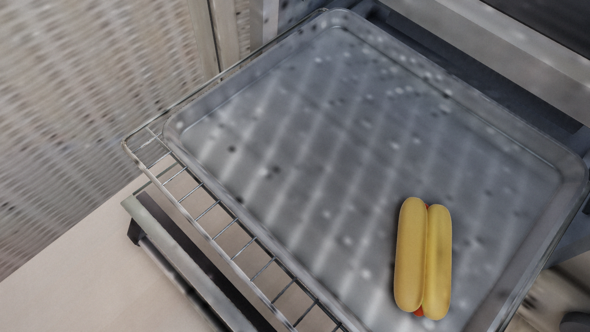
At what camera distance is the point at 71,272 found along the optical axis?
1.072 feet

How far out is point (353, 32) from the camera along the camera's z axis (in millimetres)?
334

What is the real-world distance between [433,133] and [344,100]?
77 millimetres

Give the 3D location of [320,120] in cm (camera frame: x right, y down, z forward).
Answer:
(2.0, -3.6, 28.5)

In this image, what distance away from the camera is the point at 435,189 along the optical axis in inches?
10.18

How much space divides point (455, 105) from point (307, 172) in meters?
0.141

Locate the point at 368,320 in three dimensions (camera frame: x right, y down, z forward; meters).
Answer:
(0.044, 0.093, 0.214)

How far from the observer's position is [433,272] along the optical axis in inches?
8.34

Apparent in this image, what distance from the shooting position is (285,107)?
0.290m

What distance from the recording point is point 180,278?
309mm

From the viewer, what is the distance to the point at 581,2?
19.9cm

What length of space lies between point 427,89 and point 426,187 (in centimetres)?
9.5

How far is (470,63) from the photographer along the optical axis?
39.2cm

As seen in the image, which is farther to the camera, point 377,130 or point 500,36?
point 377,130

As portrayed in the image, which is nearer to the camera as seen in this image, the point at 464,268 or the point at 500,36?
the point at 500,36

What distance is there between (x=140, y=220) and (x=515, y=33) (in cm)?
30.3

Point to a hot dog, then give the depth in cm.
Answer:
[426,273], 21.4 cm

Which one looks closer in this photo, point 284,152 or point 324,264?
point 324,264
